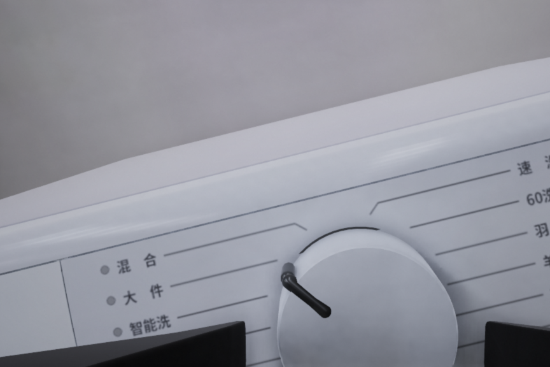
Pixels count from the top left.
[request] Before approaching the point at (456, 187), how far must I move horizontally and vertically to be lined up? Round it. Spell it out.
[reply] Three centimetres right, four centimetres up
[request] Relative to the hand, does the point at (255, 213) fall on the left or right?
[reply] Left
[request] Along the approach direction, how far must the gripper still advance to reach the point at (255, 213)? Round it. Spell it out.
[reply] Two centimetres
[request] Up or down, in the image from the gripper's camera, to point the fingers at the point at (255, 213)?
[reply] Up
